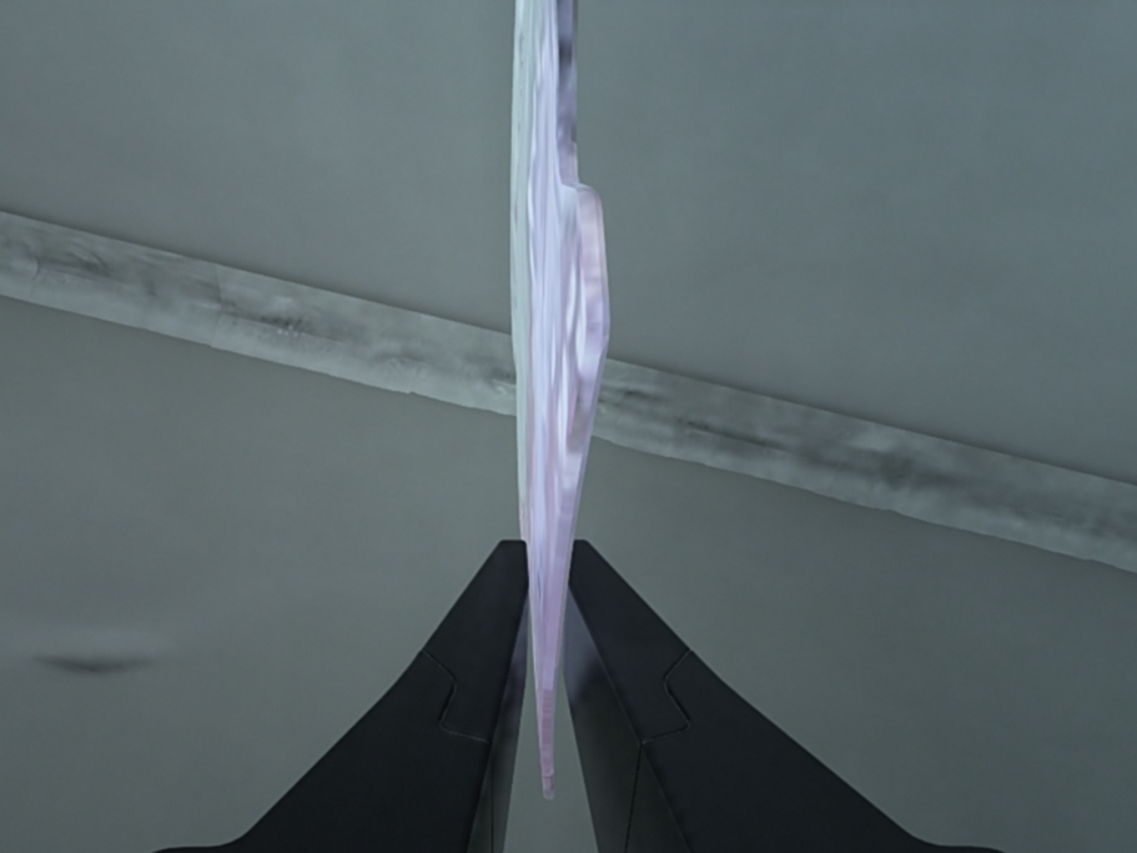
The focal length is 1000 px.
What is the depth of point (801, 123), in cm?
22.8
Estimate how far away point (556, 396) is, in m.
0.10
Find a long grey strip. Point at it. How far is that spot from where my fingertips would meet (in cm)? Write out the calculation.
Where the fingertips would meet: pixel (547, 556), depth ≈ 15.1 cm
Long grey strip: pixel (791, 447), depth ≈ 32.0 cm
Ahead = object depth − fingertip depth = 32.0 − 15.1 = 16.9 cm
Right of the fingertips ≈ 8.6 cm
Down from the fingertips ≈ -2.2 cm
Distance = √(ahead² + right² + down²) = √(16.9² + 8.6² + (-2.2)²) = 19.1 cm
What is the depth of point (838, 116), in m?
0.22
